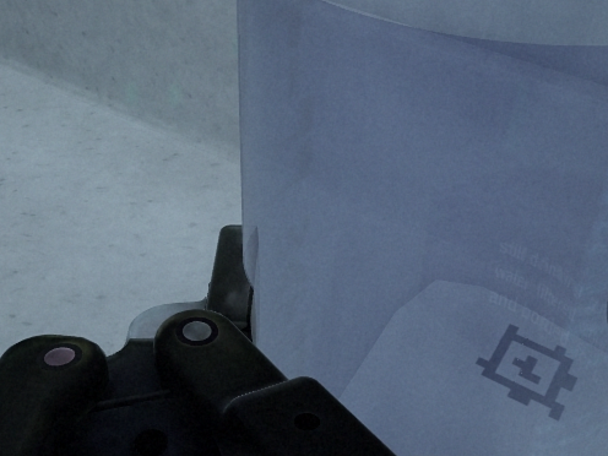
Prompt: Please determine whether the point at (211,391) is closer to the camera than the point at (70,270). Answer yes or no.
Response: yes

Prompt: How far is the point at (209,217) from me, looking through this camera? (Unit: centimetres)
Response: 43.8 cm

Prompt: How far into the scene is the point at (346,416), counting from the camera? (Unit: centimetres)
Response: 9.6 cm

Prompt: Estimate depth: the point at (23,124). (Unit: centimetres)
Response: 48.8 cm

Prompt: So which is further, the point at (233,19) or the point at (234,424)?
Response: the point at (233,19)

Prompt: Give me the direct distance from the point at (209,217) to the point at (70,270). (Unit: centimetres)
Response: 7.5 cm

Prompt: What's the as-the-crow-flies distance from the point at (234,424) to the point at (211,391)? (Unit: centimetres)
Response: 1.0 cm

